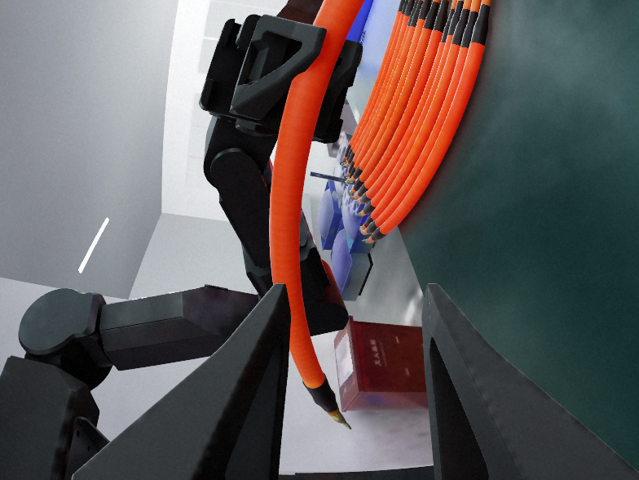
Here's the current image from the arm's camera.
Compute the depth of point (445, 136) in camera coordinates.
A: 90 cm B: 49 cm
B
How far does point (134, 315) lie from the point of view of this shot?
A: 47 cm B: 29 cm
A
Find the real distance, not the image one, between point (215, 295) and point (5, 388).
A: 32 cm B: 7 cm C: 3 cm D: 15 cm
A
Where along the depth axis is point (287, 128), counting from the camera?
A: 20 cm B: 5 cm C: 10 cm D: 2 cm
A
